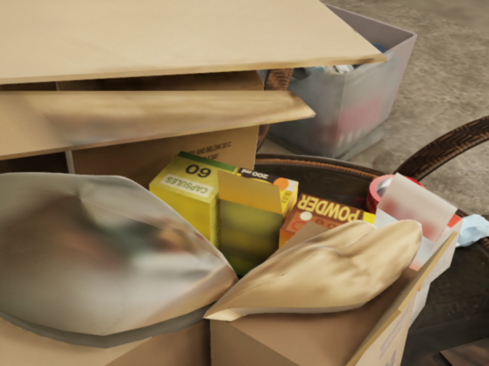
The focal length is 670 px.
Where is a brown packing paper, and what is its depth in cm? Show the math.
Pixel: (295, 278)
Edges: (225, 320), (422, 234)
Size in the image = sqrt((422 - 225)^2 + (320 - 234)^2) = 215 px
Real size: about 22.6 cm
Depth = focal length * real size / size in the image = 670 * 22.6 / 215 = 70.4 cm
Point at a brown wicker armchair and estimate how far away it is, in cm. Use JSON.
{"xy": [416, 170], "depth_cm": 144.3}
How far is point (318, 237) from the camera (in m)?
0.703
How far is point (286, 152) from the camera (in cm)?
256.0
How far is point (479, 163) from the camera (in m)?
2.527
